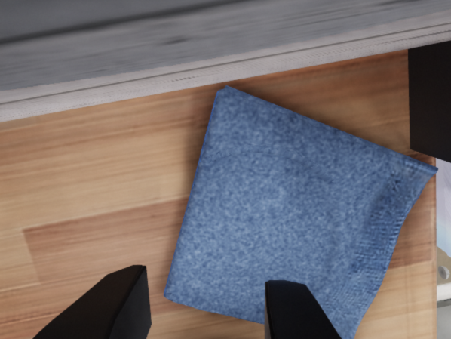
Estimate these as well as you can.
> Before grasping point (375,235), does the gripper need to go left?
no
> alignment move for the blue folded cloth near (348,193) in inches? Answer in a sentence.
Relative to where the gripper currently aims, the blue folded cloth near (348,193) lies 2.4 in right and 0.7 in up.
> how far in front of the tool tip is point (375,235), along the approach
Measure in inches. Answer in a sentence.
Only counting the approach direction, point (375,235) is forward of the fingertip plane by 1.9 in.
